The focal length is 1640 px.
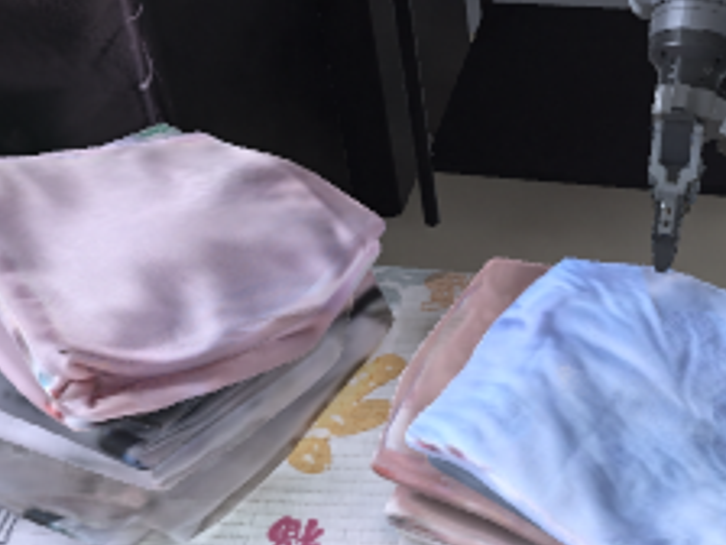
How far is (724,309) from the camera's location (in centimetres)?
126.8

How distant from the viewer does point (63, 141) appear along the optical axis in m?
1.61

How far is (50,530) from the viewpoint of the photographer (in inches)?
50.54

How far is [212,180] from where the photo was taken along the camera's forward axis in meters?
1.39

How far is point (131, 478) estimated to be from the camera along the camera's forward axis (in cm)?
125.8

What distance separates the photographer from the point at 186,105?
1.60 meters

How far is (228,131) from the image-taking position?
170.7cm

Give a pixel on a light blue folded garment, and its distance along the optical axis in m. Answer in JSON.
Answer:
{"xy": [659, 394], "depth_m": 1.186}

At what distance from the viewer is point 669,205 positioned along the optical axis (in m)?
1.28
